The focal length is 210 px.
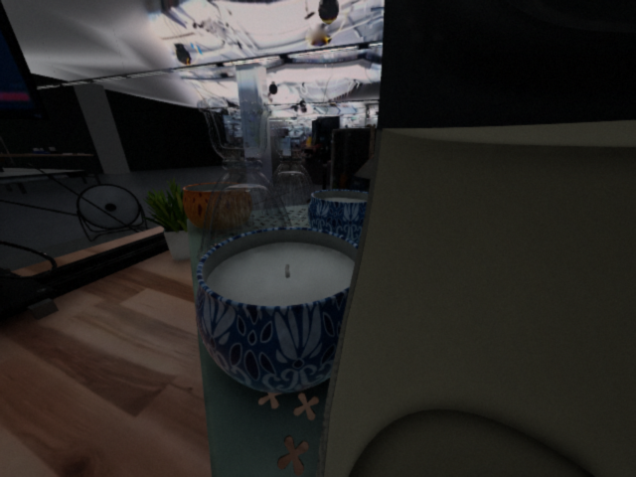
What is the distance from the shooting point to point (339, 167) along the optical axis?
0.225 m

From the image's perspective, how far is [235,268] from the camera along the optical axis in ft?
0.265

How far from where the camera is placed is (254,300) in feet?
0.212

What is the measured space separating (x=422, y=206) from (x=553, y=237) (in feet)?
0.099

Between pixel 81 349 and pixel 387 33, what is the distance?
0.395 metres

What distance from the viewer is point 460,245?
38 millimetres

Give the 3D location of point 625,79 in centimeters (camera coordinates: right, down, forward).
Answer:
(4.4, -2.3, 3.0)

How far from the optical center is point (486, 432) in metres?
0.055

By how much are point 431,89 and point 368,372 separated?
4.1 cm

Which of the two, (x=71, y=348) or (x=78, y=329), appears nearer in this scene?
(x=71, y=348)

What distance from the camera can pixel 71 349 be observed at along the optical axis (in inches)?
9.72

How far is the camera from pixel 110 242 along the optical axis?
0.519 meters

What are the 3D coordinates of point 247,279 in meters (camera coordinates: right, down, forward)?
(-0.025, 0.015, 0.075)

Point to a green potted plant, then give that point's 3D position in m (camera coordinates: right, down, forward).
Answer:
[167,217], at (-0.284, -0.040, 0.394)

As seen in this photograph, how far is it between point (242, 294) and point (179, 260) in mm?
466

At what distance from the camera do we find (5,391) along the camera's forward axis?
0.668 feet

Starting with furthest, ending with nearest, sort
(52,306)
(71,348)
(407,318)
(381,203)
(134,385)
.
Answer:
1. (52,306)
2. (71,348)
3. (134,385)
4. (407,318)
5. (381,203)
